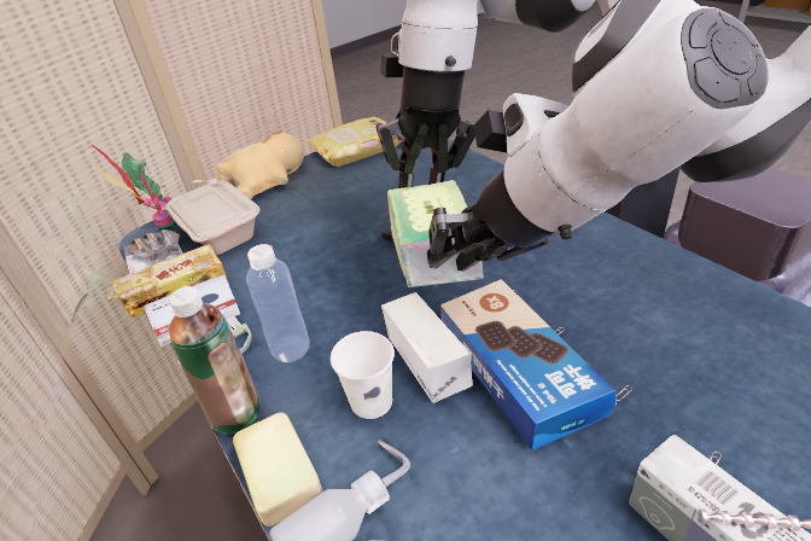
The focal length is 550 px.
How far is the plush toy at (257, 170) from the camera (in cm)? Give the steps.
Physical size ≈ 9.5 cm
Opposite edges: (245, 147), (267, 188)
Apparent size = √((267 - 245)² + (188 - 147)²) = 47 px
Distance = focal length · physical size / apparent size = 550 · 9.5 / 47 = 111.2 cm
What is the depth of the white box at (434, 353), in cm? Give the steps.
Physical size ≈ 14.1 cm
Opposite edges: (398, 299), (460, 391)
Apparent size = √((460 - 398)² + (391 - 299)²) = 111 px
Distance = focal length · physical size / apparent size = 550 · 14.1 / 111 = 69.9 cm
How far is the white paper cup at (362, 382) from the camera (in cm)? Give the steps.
Physical size ≈ 10.2 cm
Opposite edges: (362, 332), (362, 417)
Apparent size = 417 - 332 = 85 px
Distance = focal length · physical size / apparent size = 550 · 10.2 / 85 = 66.0 cm
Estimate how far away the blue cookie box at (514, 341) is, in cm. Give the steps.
Physical size ≈ 21.2 cm
Opposite edges: (476, 289), (579, 428)
Apparent size = √((579 - 476)² + (428 - 289)²) = 173 px
Distance = focal length · physical size / apparent size = 550 · 21.2 / 173 = 67.4 cm
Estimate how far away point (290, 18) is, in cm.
140.5
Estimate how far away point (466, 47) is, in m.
0.631
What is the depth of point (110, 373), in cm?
138.1
